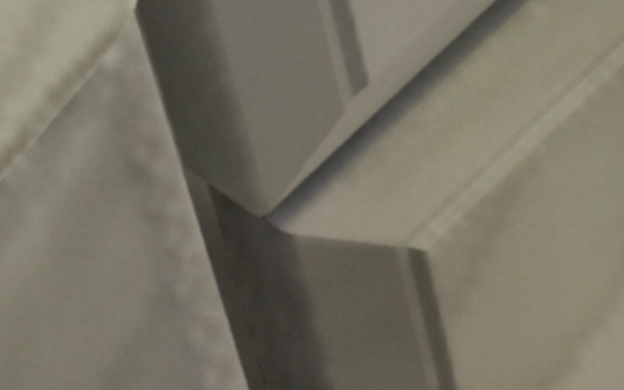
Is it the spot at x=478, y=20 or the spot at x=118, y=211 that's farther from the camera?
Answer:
The spot at x=478, y=20, by depth.
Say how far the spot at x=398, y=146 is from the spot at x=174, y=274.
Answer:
About 52 mm, straight-line.
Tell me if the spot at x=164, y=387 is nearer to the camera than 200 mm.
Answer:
nope
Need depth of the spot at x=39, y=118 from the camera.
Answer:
393 mm.
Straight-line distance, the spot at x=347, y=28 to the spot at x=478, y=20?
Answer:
I'd say 34 mm.
